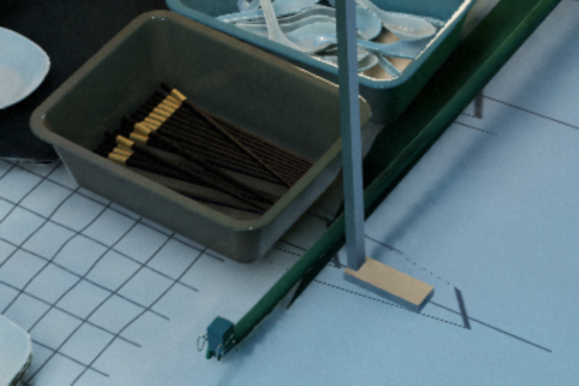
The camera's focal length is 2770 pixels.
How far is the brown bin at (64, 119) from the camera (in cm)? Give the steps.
True size ~ 29.4 cm
Edge pixels: (76, 71), (323, 191)
Size in pixels = sqrt((323 - 76)**2 + (191 - 71)**2) = 275 px
Distance = focal length * true size / size in pixels = 2770 * 29.4 / 275 = 296.1 cm
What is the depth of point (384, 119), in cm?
297.5
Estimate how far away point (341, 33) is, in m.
2.60
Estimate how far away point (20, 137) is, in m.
2.97
